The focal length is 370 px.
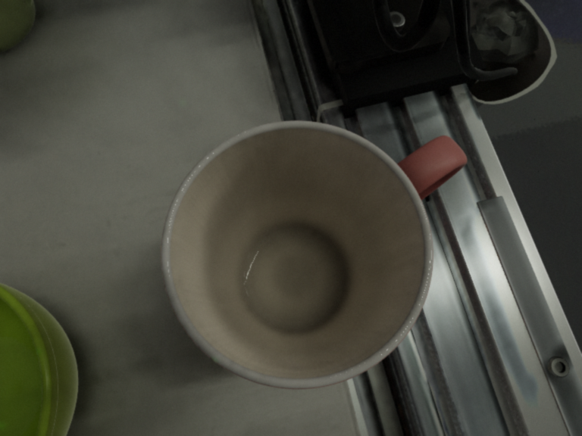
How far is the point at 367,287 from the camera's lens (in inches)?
6.85

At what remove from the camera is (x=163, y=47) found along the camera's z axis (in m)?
0.25

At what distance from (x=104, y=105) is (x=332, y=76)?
147 millimetres

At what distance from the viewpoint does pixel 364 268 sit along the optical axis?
18.3cm

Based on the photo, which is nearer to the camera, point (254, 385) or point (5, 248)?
point (254, 385)

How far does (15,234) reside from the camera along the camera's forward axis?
0.718 feet

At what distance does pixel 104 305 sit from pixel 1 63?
182 millimetres

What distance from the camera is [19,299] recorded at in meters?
0.15

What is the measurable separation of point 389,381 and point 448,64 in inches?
7.39

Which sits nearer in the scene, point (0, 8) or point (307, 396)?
point (307, 396)

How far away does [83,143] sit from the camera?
233 mm

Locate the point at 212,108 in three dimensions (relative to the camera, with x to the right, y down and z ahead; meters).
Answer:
(-0.051, -0.071, 0.239)

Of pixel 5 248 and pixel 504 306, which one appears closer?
pixel 504 306

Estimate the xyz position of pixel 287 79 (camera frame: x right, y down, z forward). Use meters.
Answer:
(-0.002, -0.099, 0.265)

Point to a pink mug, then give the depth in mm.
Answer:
(270, 219), 200 mm

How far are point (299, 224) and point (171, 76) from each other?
0.437 feet

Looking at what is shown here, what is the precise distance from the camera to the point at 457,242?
202mm

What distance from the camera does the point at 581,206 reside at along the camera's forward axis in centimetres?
22.1
